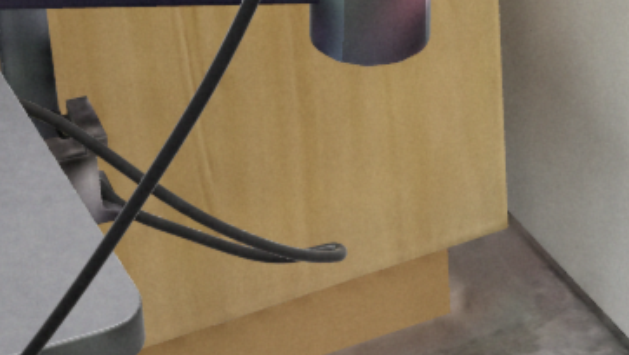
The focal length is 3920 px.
The image puts the point at (11, 218) at a depth of 4.2 ft.
The point at (303, 188) appears at a camera distance of 7.4 ft.
The camera is separated from the point at (421, 93) by 7.4 ft.
From the viewpoint, the point at (602, 21) is farther than the point at (212, 73) by approximately 4.6 ft.
In this image, the depth of the point at (26, 270) is roughly 4.1 ft.
The real-world distance between the point at (26, 270) and the point at (11, 218) is approximately 0.1 ft.
The depth of the point at (438, 51) is 7.4 ft.
